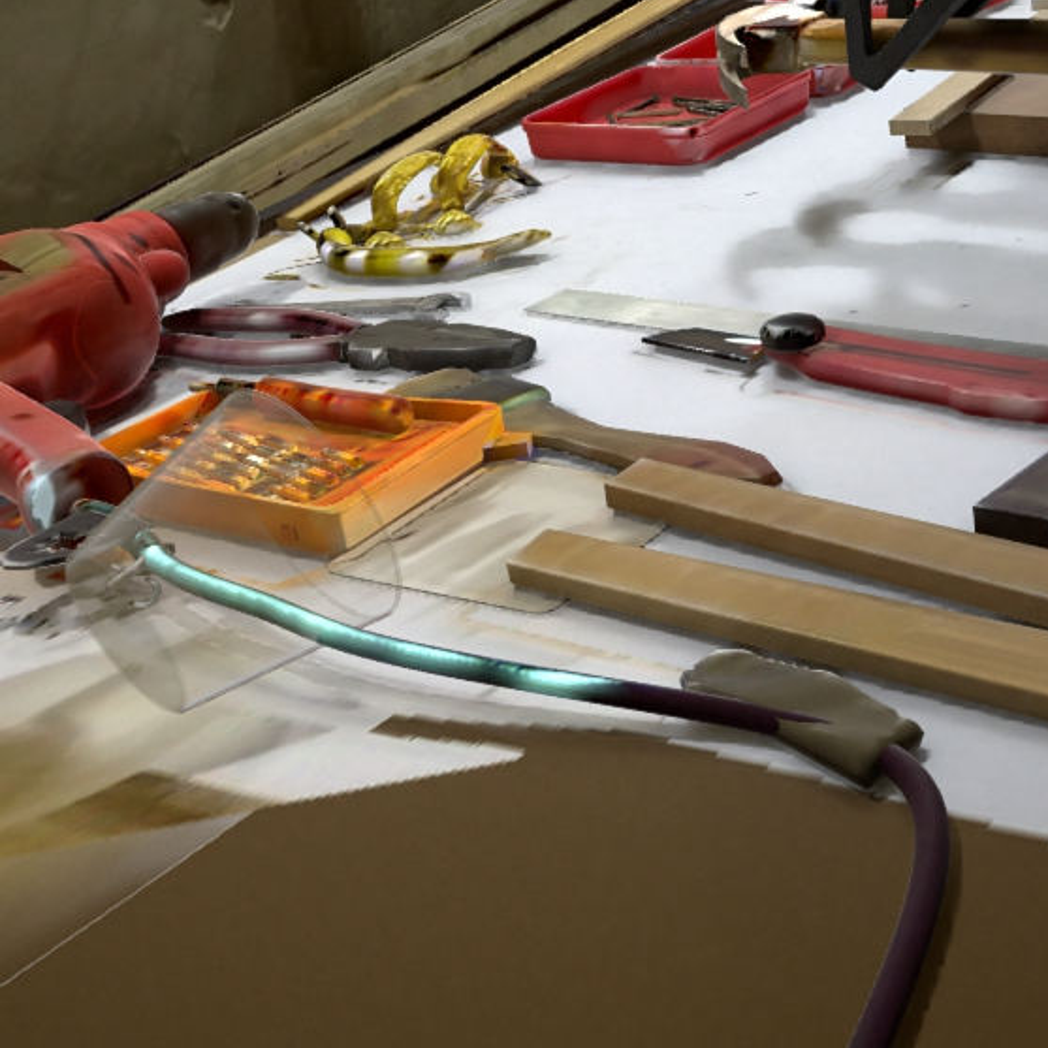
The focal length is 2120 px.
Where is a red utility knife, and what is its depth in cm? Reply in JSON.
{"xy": [900, 379], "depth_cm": 72.9}
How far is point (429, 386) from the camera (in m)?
0.794
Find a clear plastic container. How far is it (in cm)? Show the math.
Position in the image: (222, 508)
Opposite edges: (130, 684), (347, 466)
Span in pixels = √((347 - 130)² + (684 - 466)²) = 308 px
True span ≈ 9.0 cm
Depth = focal length × true span / span in pixels = 2120 × 9.0 / 308 = 61.9 cm
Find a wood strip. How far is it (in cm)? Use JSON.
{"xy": [742, 601], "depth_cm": 59.1}
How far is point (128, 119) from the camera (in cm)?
106.9
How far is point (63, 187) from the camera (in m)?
1.037
